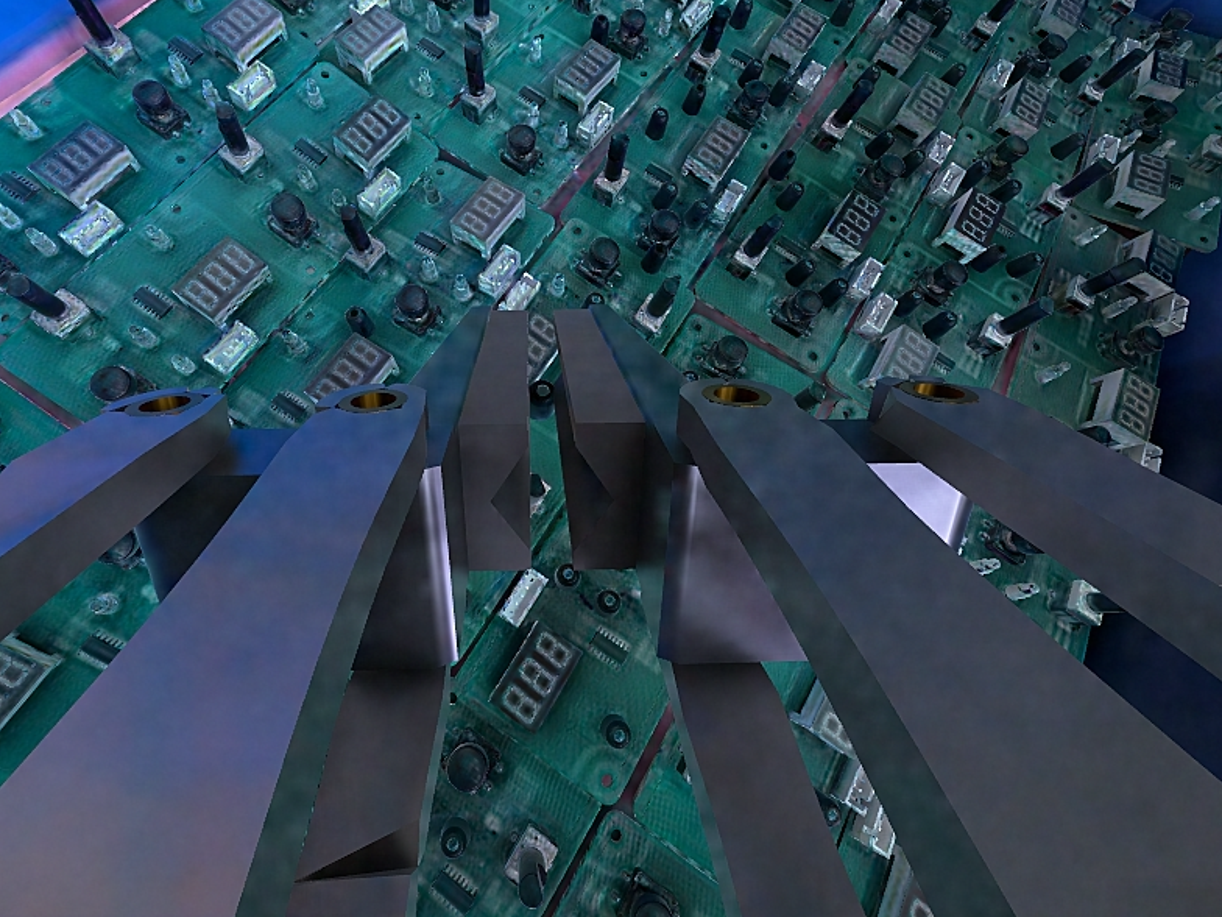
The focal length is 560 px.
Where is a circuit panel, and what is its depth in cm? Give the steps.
Position in the image: (167, 287)
Opposite edges: (42, 394), (390, 101)
Size in pixels = √((390 − 42)² + (394 − 101)²) = 455 px
True size ≈ 13.6 cm
Depth = focal length × true size / size in pixels = 560 × 13.6 / 455 = 16.7 cm
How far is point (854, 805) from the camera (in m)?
0.147
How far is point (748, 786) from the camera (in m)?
0.045
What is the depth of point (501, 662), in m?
0.151
